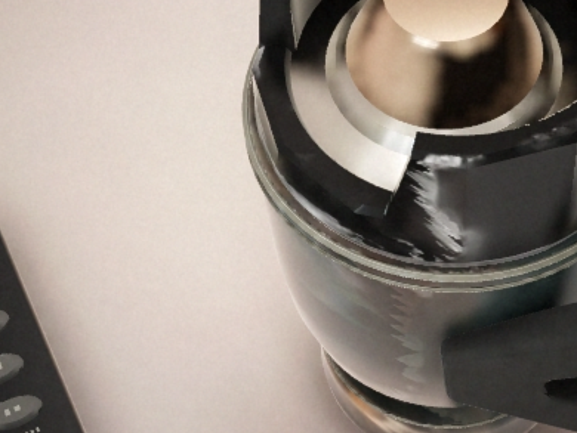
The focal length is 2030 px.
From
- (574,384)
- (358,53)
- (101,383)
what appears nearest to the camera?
(358,53)

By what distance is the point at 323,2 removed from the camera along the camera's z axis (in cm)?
29.9

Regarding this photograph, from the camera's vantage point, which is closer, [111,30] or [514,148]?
[514,148]

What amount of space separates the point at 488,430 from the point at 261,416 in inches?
1.64

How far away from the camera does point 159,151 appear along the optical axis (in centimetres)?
39.0

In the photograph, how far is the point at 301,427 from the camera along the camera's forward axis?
355 millimetres

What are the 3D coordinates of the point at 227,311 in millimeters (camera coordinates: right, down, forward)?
(-11, 17, 369)

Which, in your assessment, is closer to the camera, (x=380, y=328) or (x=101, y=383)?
(x=380, y=328)

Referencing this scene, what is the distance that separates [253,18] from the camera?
16.02 inches

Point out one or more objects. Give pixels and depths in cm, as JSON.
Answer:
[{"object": "glass container", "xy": [450, 216], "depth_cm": 27.2}]

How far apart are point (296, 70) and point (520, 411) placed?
0.063 metres

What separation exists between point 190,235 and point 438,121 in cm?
10.8

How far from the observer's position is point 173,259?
0.376m

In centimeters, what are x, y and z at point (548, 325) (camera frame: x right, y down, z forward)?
(3.7, 1.6, 29.0)

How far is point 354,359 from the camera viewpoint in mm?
317

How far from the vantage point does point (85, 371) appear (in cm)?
36.4

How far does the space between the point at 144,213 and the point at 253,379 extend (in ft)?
0.137

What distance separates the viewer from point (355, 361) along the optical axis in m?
0.317
